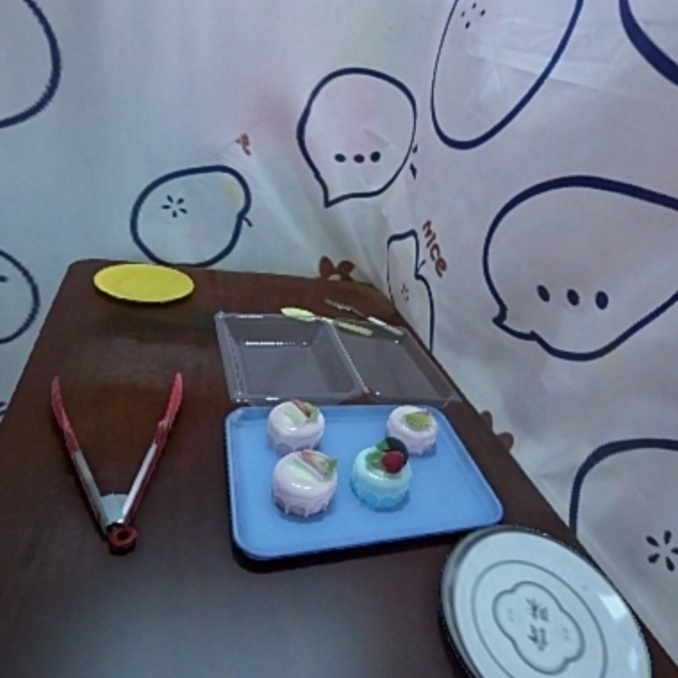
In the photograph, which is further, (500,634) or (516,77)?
(516,77)

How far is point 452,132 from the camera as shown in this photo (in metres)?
0.669

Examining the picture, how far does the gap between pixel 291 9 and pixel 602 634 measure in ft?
3.151

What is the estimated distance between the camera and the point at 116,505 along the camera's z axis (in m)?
0.448

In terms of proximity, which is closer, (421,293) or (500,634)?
(500,634)

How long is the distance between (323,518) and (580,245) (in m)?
0.421

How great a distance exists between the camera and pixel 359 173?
38.44 inches

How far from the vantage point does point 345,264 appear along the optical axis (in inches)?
42.27

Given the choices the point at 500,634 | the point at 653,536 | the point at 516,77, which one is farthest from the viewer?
the point at 516,77

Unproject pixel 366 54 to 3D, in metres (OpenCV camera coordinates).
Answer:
(0.070, -0.496, 0.860)

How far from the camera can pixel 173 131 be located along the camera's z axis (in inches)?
33.49

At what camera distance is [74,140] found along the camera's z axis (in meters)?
0.844

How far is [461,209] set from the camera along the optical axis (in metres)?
0.664

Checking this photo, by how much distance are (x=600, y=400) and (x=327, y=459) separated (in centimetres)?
32.4

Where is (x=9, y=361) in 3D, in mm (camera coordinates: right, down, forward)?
(-623, 58, 1024)

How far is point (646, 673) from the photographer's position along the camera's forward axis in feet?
1.158

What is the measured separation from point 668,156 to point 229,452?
0.531 meters
